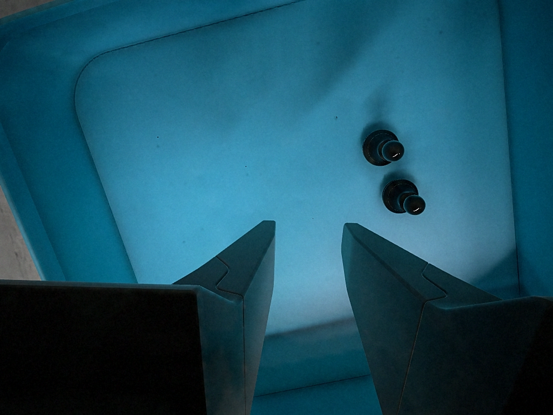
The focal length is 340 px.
What is the direct line distance between the black chess pawn at (379, 155) and the surface at (376, 208), in centimeters? No need to be exact. 3 cm
What's the distance from my viewpoint to the surface at (105, 238), in centimeters? No need to be exact. 15 cm
From where this photo was taken, how far away is the black chess pawn at (379, 155), in centimeters? No need to be exact. 14 cm
Find the distance between the surface at (469, 154) and the surface at (465, 91). Answer in centimeters. No need to be exact. 3 cm
How far away from the viewer does the surface at (229, 121) sit, in centimeters? No need to be exact. 15 cm
Now find how far the surface at (105, 238) is from the surface at (429, 24). Answer in centimeters. No need to be exact. 17 cm
How far away does the surface at (376, 208) sit from the point where this was shot, in centimeters? No need to be exact. 16 cm
Need depth of the surface at (429, 24) from the camera. Answer in centimeters. No need to be exact. 14 cm
